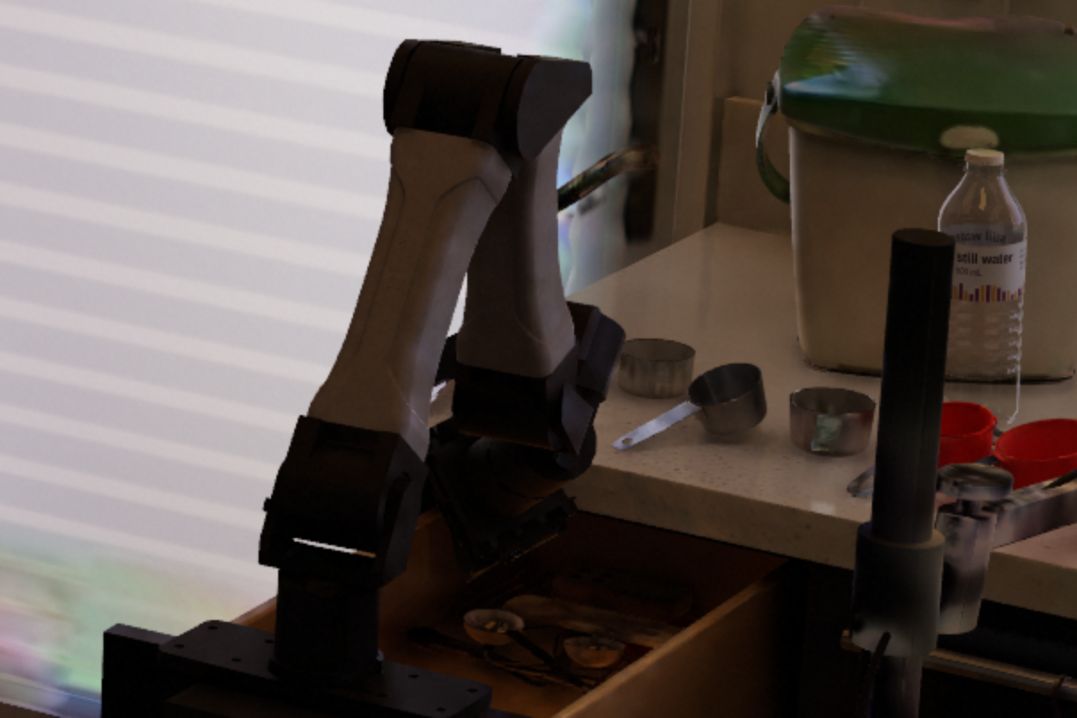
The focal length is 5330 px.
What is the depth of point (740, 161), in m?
4.284
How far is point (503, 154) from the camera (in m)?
3.260
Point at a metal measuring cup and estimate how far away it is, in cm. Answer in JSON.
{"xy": [815, 416], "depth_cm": 372.1}
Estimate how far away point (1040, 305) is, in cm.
390.6
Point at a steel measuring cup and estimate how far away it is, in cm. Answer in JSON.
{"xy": [735, 394], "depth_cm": 378.6}
